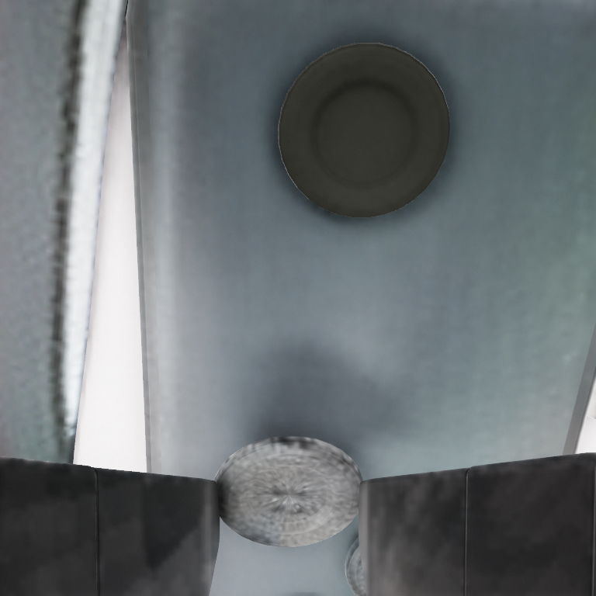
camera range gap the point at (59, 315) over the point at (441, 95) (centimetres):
2
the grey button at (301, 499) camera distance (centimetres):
11
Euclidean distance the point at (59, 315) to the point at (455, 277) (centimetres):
7
